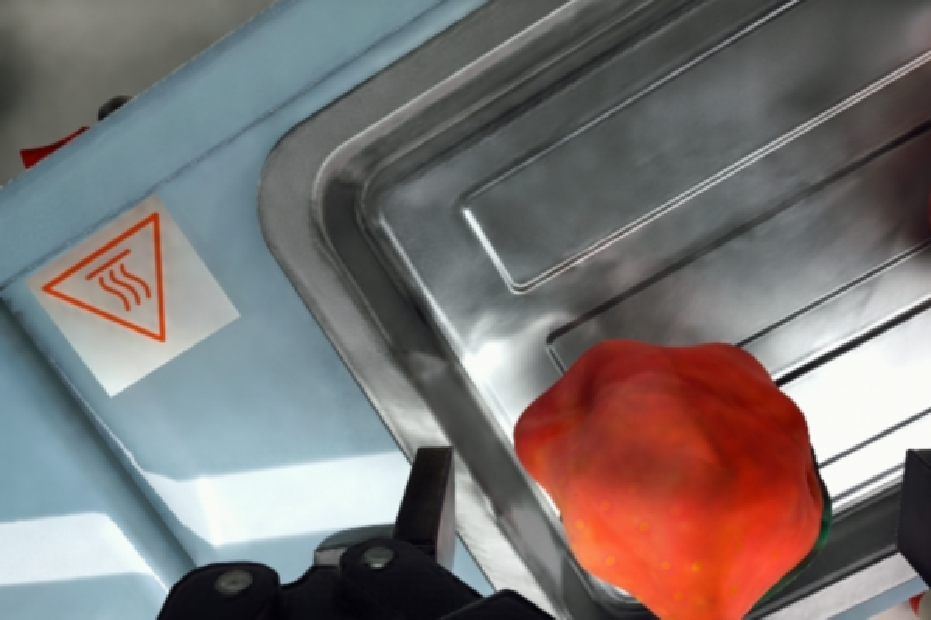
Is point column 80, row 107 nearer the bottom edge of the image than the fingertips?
No.
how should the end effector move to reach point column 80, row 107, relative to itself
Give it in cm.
22.3 centimeters left, 7.0 centimeters up, 21.3 centimeters forward.
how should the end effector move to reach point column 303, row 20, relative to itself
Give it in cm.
7.2 centimeters left, 8.9 centimeters up, 0.9 centimeters forward.
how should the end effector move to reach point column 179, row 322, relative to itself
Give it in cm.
10.2 centimeters left, 2.8 centimeters up, 0.8 centimeters forward.
